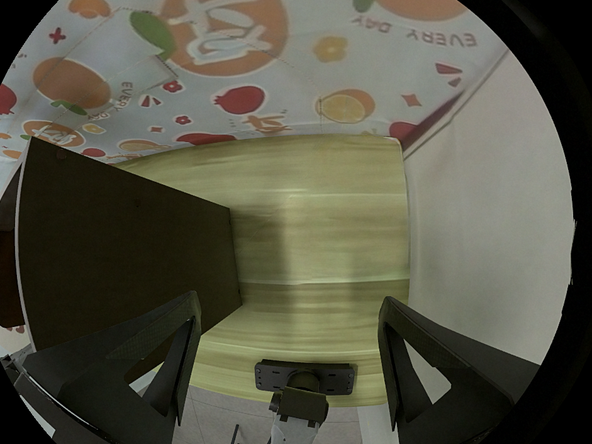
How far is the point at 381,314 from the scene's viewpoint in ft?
0.317

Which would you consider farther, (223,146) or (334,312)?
(223,146)

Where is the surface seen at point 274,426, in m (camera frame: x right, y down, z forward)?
(-0.028, 0.275, 0.209)

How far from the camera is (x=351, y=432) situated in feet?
3.288

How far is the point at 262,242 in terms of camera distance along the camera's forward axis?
0.427m

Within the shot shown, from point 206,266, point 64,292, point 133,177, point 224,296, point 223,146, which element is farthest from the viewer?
point 223,146

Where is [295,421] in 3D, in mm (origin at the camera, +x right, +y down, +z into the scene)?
(0, 270, 217)

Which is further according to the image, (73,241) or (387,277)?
(387,277)

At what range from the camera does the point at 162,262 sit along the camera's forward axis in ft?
0.706

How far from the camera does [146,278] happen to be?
7.25 inches

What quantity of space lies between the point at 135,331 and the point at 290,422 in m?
0.291

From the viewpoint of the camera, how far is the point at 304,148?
43.2 centimetres

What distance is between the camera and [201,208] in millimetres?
323

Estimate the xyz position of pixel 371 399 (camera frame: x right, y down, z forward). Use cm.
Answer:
(17.0, 39.5, 36.8)

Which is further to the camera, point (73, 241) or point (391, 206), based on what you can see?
point (391, 206)

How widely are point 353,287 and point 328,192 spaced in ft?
0.610

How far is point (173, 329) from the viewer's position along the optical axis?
0.069 meters

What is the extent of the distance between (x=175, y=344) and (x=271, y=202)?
365 mm

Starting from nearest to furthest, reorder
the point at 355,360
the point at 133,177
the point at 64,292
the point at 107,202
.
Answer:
the point at 64,292
the point at 107,202
the point at 133,177
the point at 355,360

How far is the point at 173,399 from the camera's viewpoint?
60 millimetres

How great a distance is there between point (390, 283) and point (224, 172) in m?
0.406

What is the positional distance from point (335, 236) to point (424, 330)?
35.1cm

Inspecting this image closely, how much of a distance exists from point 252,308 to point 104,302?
0.320 metres
